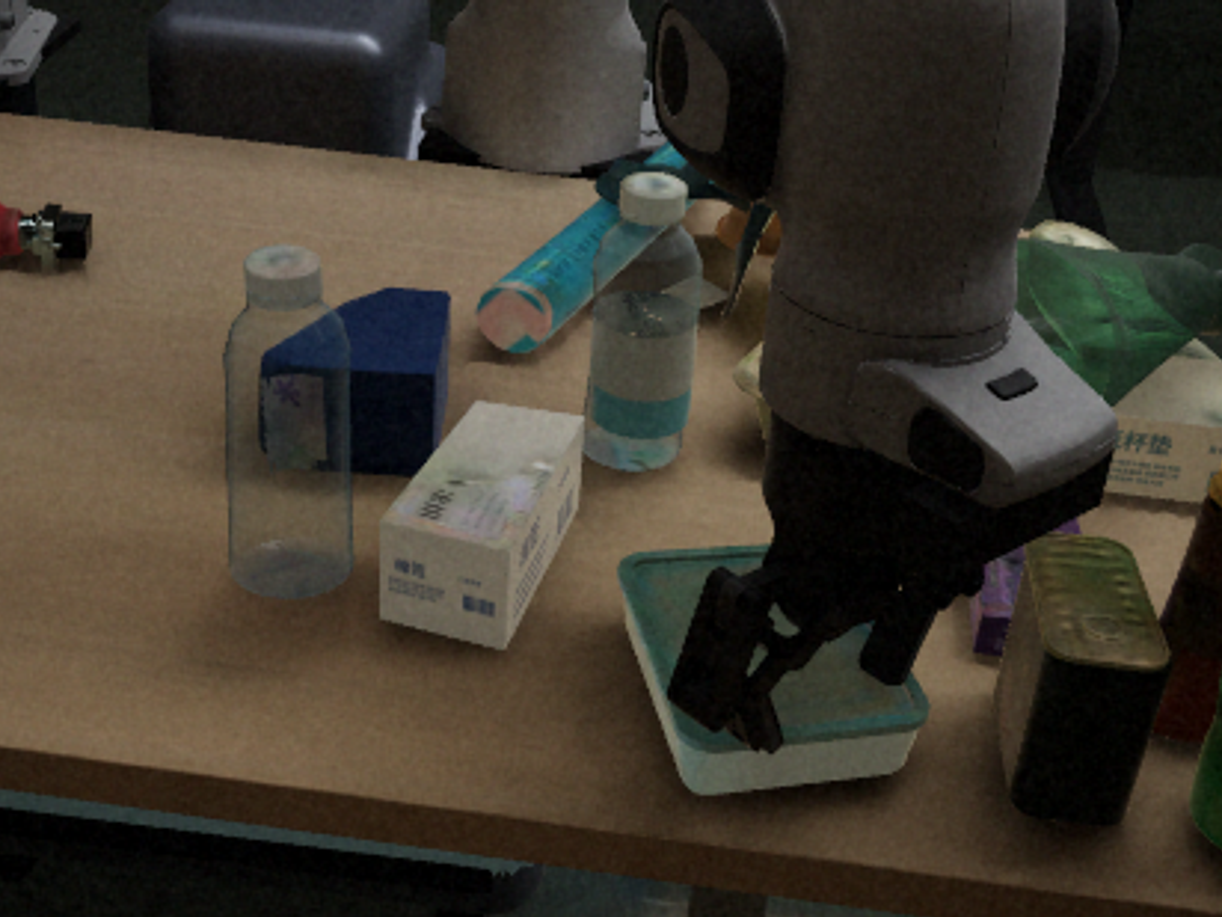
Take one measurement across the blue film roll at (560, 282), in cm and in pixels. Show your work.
True size ~ 4.4 cm
Endpoints: (536, 252), (581, 308)
Size in pixels = sqrt((581 - 536)**2 + (308 - 252)**2) = 72 px
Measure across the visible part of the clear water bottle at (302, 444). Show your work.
True size ~ 5.6 cm
Endpoints: (225, 446), (349, 443)
Size in pixels = sqrt((349 - 225)**2 + (446 - 443)**2) = 124 px
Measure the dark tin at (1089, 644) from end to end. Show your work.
True size ~ 12.7 cm
Endpoints: (1052, 821), (1111, 540)
Size in pixels = sqrt((1111 - 1052)**2 + (821 - 540)**2) = 287 px
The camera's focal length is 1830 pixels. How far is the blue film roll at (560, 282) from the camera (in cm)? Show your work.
Depth = focal length * true size / size in pixels = 1830 * 4.4 / 72 = 111.8 cm
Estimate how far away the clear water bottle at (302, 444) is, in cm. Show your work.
Depth = focal length * true size / size in pixels = 1830 * 5.6 / 124 = 82.6 cm
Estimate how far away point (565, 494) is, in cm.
91.4
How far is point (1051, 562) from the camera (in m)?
0.791
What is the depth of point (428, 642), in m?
0.853
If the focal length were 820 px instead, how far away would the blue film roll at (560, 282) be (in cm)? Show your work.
Depth = focal length * true size / size in pixels = 820 * 4.4 / 72 = 50.1 cm
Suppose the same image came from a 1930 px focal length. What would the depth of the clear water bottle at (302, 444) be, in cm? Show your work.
Depth = focal length * true size / size in pixels = 1930 * 5.6 / 124 = 87.2 cm
